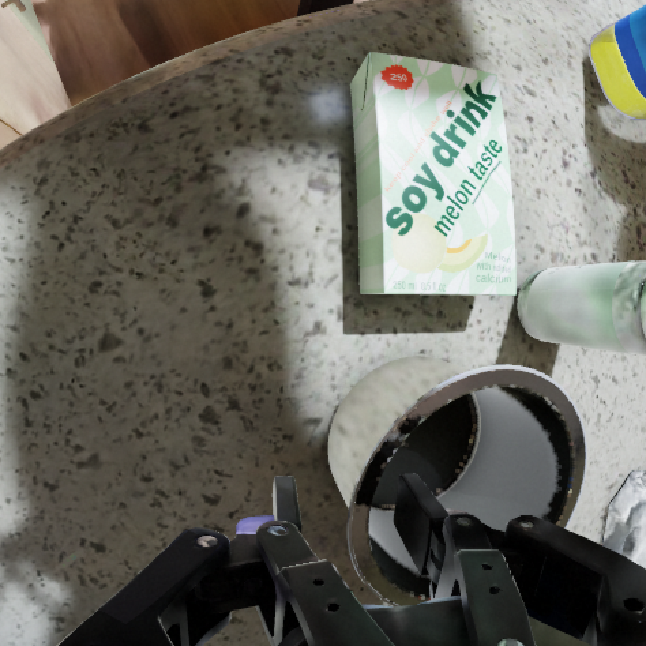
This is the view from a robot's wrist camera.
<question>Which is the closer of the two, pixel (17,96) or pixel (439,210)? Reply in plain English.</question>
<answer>The nearer one is pixel (439,210).</answer>
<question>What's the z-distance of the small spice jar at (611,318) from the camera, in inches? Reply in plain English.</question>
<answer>Somewhere near 6.4 inches.</answer>
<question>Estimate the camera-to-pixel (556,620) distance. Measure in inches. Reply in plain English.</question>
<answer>Estimated at 3.7 inches.</answer>
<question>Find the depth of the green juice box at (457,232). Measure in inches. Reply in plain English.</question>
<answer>It's roughly 7.4 inches from the lens.</answer>
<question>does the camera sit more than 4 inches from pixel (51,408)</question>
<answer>yes</answer>
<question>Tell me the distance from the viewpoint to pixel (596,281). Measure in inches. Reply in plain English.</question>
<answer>Its depth is about 6.9 inches.</answer>
